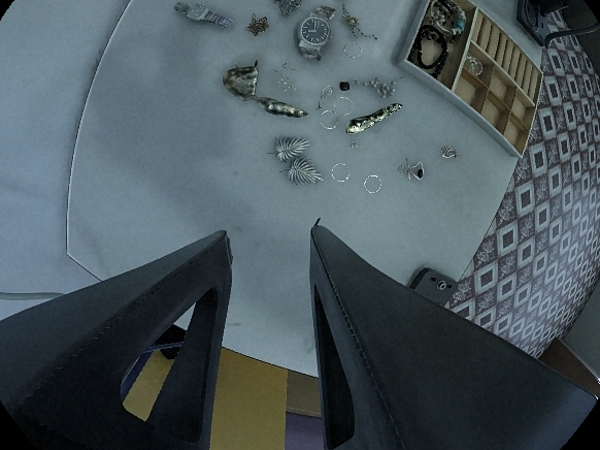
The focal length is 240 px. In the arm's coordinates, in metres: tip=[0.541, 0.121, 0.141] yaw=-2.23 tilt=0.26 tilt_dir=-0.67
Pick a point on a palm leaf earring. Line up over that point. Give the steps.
Palm leaf earring: pixel (296, 145)
Where the gripper would land: (289, 176)
Offset right in the image ≈ 0.006 m
Offset up in the image ≈ 0.033 m
Image right, in the arm's axes = (cos(yaw), sin(yaw)) = (cos(-2.23), sin(-2.23)) = (-0.612, -0.790)
Image up, in the arm's axes = (-sin(yaw), cos(yaw)) = (0.790, -0.612)
Move = offset right × image right + offset up × image up = 0.006 × (-0.612, -0.790) + 0.033 × (0.790, -0.612) = (0.022, -0.025) m
Goal = tip + move = (0.541, 0.121) + (0.022, -0.025) = (0.563, 0.096) m
Distance to move = √(0.022² + (-0.025)²) = 0.033 m
Lined up already (within 0.02 m)? 0.033 ≥ 0.02, so no
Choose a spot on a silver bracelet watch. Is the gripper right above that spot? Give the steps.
Silver bracelet watch: pixel (223, 21)
Where the gripper would land: (289, 176)
Offset right in the image ≈ -0.074 m
Offset up in the image ≈ 0.178 m
Image right, in the arm's axes = (cos(yaw), sin(yaw)) = (cos(-2.23), sin(-2.23)) = (-0.612, -0.790)
Image up, in the arm's axes = (-sin(yaw), cos(yaw)) = (0.790, -0.612)
Move = offset right × image right + offset up × image up = -0.074 × (-0.612, -0.790) + 0.178 × (0.790, -0.612) = (0.186, -0.050) m
Goal = tip + move = (0.541, 0.121) + (0.186, -0.050) = (0.727, 0.071) m
Distance to move = √(0.186² + (-0.050)²) = 0.193 m
Lined up (within 0.02 m)? 0.193 ≥ 0.02, so no
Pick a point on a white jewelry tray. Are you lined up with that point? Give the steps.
White jewelry tray: pixel (511, 118)
Where the gripper would land: (289, 176)
Offset right in the image ≈ 0.294 m
Offset up in the image ≈ 0.092 m
Image right, in the arm's axes = (cos(yaw), sin(yaw)) = (cos(-2.23), sin(-2.23)) = (-0.612, -0.790)
Image up, in the arm's axes = (-sin(yaw), cos(yaw)) = (0.790, -0.612)
Move = offset right × image right + offset up × image up = 0.294 × (-0.612, -0.790) + 0.092 × (0.790, -0.612) = (-0.107, -0.289) m
Goal = tip + move = (0.541, 0.121) + (-0.107, -0.289) = (0.434, -0.168) m
Distance to move = √((-0.107)² + (-0.289)²) = 0.308 m
Lined up (within 0.02 m)? 0.308 ≥ 0.02, so no
